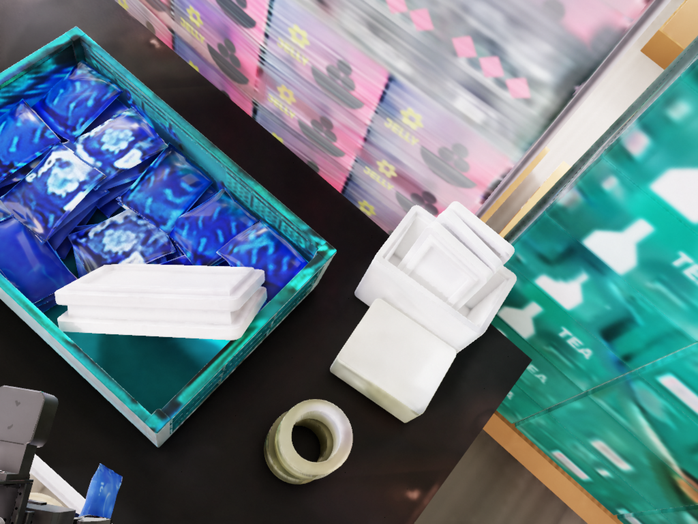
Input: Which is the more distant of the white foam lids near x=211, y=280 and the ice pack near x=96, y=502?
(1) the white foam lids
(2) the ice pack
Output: 1
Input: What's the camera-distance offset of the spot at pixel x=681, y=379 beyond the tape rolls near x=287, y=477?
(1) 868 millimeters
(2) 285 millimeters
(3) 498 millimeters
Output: 2
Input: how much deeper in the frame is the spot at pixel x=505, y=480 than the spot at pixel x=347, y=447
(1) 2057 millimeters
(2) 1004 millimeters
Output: 2
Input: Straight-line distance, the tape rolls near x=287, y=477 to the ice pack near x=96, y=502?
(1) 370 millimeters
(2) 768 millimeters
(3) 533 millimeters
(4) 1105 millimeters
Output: 1
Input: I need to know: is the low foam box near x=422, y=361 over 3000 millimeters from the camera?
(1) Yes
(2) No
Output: 2
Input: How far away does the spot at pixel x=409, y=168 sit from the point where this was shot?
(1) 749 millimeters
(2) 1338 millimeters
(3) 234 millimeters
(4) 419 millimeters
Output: 2
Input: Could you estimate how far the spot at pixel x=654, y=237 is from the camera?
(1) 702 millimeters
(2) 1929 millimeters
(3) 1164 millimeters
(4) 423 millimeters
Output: 3
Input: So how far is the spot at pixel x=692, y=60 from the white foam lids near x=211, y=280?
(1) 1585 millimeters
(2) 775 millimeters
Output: 2
